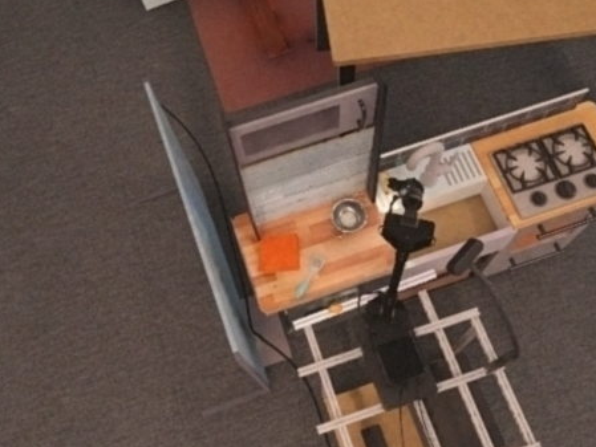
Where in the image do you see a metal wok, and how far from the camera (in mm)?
(345, 215), 1690 mm

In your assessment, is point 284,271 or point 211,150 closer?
point 284,271

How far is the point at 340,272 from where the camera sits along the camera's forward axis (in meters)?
1.632

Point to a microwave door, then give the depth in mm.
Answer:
(323, 126), 1353 mm

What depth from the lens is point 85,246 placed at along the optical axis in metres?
2.251

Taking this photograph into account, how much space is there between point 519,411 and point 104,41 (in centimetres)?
212.0

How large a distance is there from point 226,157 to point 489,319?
43.84 inches

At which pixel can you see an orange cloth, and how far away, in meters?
(279, 251), 1.653 meters

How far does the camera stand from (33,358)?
2105mm

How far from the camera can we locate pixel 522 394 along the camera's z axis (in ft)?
6.556

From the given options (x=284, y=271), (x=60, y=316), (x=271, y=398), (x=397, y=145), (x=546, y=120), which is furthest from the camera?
(x=397, y=145)

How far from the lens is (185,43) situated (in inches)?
101.19

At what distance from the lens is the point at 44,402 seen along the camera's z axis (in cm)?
205.0

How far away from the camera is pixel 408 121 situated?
7.829 ft

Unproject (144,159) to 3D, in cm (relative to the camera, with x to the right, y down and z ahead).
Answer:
(-59.3, -24.5, 237.3)

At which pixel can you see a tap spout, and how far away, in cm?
(433, 166), 161.5 cm

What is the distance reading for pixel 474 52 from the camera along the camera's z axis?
249.0 cm

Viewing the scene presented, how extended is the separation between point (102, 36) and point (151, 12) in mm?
232

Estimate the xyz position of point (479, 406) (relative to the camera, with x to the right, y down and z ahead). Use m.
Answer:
(0.459, 0.462, 1.575)

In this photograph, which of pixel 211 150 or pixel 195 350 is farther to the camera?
pixel 211 150

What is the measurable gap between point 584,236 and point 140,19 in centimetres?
196.4
